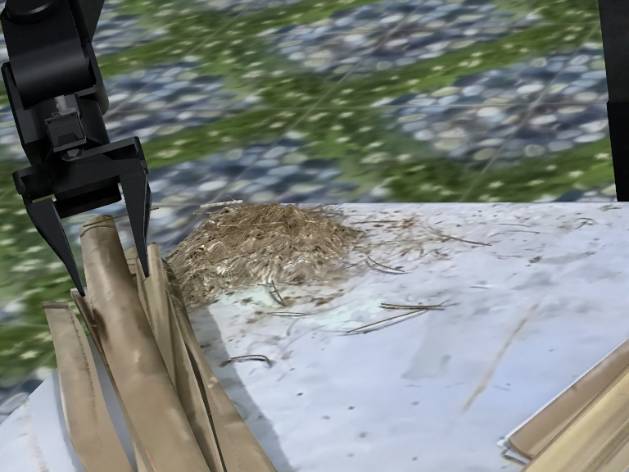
Is it the brown slat seen at (88, 437) or point (246, 228) that's closer to the camera?
=> The brown slat seen at (88, 437).
If you measured from the camera, would point (590, 450) or point (86, 320) be closer?
=> Point (590, 450).
Checking: how far is point (60, 97) from my camera right now?
=> Approximately 1.27 m.
Along the viewing direction, how far away is point (196, 385)?
=> Approximately 1.21 m.
